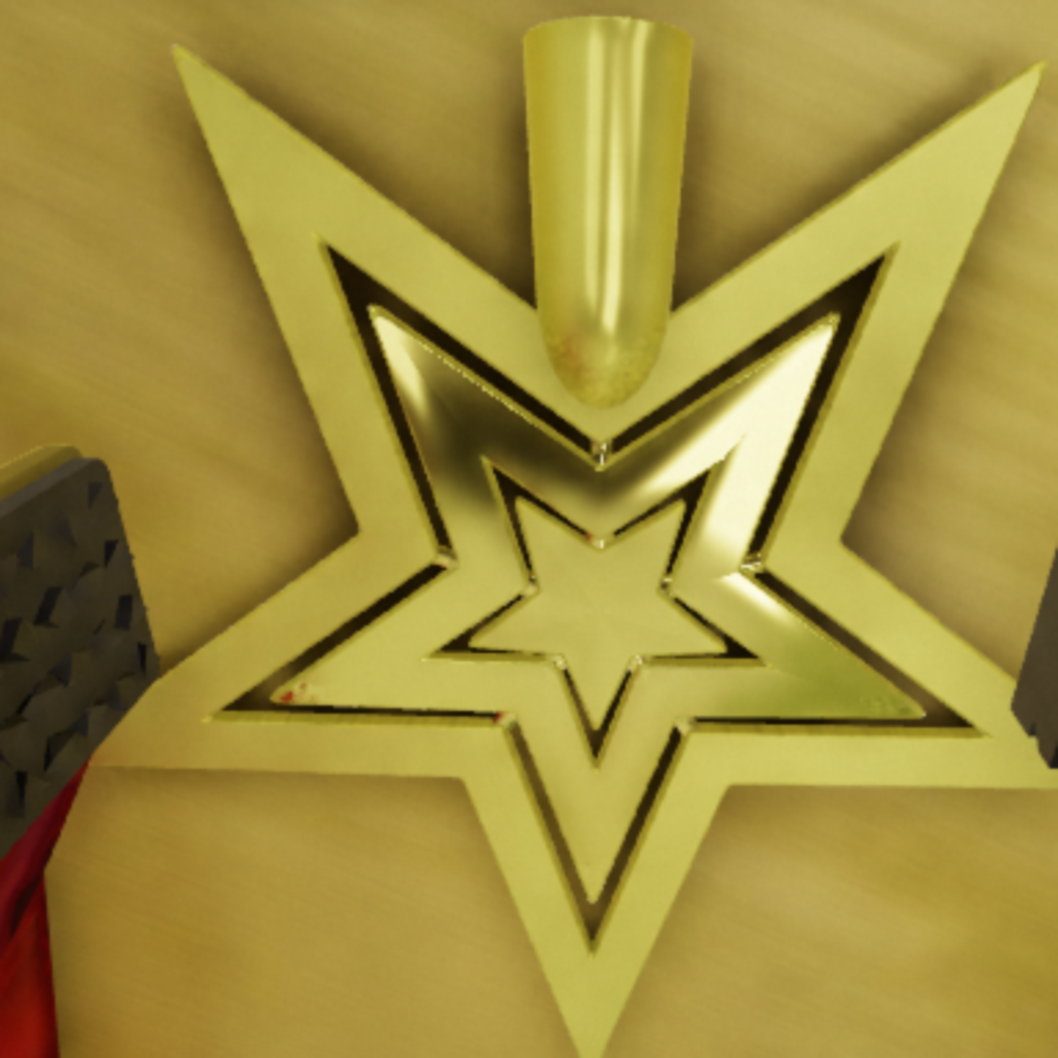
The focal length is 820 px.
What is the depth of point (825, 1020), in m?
0.13
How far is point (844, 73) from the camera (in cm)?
9.8
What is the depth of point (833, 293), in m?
0.10
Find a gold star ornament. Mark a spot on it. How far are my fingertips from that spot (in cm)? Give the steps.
Where the fingertips would meet: pixel (592, 584), depth ~ 7.2 cm
Gold star ornament: pixel (599, 106), depth ~ 8.3 cm
Ahead = object depth - fingertip depth = 8.3 - 7.2 = 1.1 cm
Right of the fingertips ~ 0.1 cm
Down from the fingertips ~ -4.8 cm
Straight-line distance = sqrt(ahead**2 + right**2 + down**2) = sqrt(1.1**2 + 0.1**2 + (-4.8)**2) = 4.9 cm
